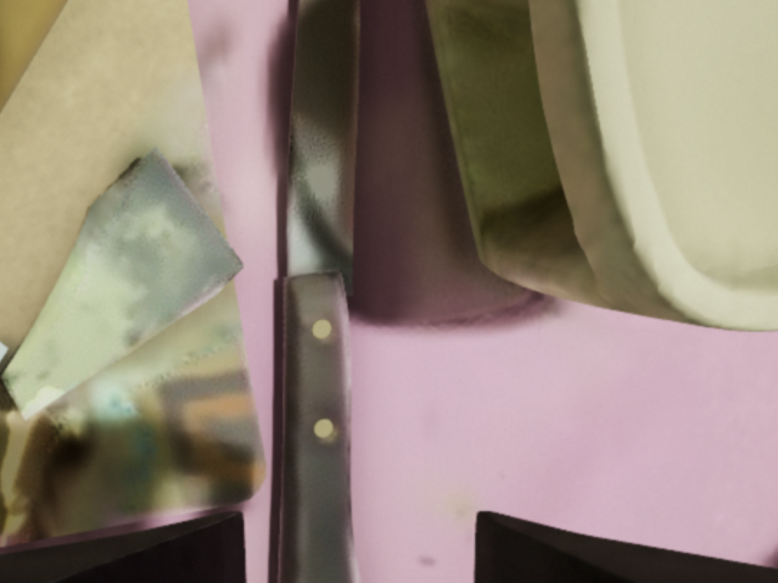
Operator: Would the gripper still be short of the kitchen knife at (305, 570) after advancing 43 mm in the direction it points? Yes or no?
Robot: Yes.
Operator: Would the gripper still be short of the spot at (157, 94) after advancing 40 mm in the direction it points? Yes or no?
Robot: Yes.
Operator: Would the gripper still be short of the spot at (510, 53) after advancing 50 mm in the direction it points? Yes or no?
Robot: Yes.
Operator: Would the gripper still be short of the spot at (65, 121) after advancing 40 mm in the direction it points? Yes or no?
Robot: Yes.
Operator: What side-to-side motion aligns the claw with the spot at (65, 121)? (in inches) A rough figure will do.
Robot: 3 in left.
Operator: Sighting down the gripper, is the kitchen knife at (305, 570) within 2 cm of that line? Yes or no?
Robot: No.
